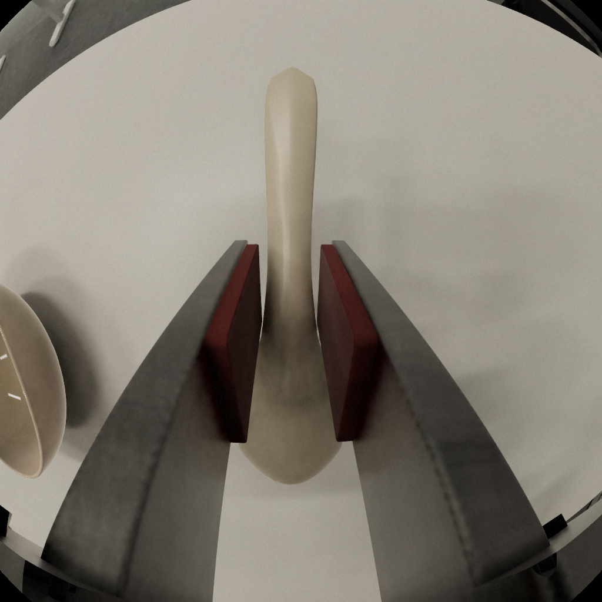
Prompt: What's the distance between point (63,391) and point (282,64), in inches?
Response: approximately 10.1 in

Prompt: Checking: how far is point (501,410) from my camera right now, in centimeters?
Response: approximately 16.1 cm

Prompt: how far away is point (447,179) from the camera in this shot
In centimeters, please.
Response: approximately 14.1 cm

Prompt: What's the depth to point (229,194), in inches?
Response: approximately 5.6 in

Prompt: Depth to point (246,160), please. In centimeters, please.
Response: approximately 14.1 cm

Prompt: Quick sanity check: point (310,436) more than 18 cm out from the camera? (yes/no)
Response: no

